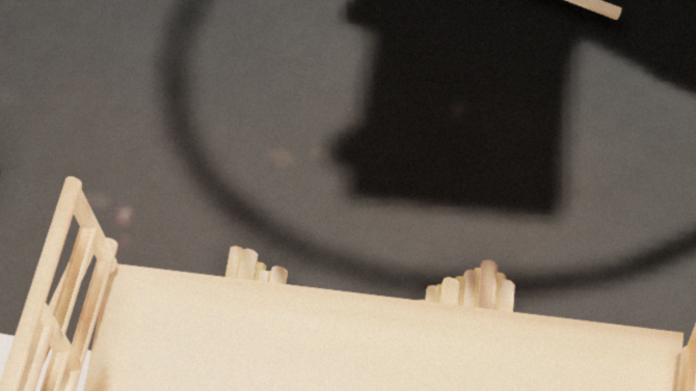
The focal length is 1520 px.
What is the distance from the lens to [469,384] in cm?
35.5

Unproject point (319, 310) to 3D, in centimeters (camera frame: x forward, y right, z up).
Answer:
(36.6, -0.7, -2.8)

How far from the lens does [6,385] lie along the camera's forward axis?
1.022 feet

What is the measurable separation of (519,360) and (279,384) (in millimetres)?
56

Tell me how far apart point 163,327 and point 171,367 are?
11mm

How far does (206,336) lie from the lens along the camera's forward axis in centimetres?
36.3

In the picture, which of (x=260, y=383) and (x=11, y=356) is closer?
(x=11, y=356)

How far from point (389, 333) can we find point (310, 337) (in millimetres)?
19

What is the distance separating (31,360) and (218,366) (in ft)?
0.168

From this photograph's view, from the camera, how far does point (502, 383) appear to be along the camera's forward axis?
1.166ft

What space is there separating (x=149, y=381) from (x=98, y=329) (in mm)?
19

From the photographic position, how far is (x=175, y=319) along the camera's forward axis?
1.199 ft

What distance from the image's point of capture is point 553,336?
361 mm

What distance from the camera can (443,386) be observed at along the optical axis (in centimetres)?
35.5

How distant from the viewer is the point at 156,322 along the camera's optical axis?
0.365m

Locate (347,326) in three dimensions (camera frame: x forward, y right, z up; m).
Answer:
(0.364, 0.000, -0.031)

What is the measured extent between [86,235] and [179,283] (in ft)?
0.103

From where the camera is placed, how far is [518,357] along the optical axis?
359mm

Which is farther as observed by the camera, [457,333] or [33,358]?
[457,333]

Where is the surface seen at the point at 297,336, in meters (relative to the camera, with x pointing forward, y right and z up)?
(0.362, -0.012, -0.034)
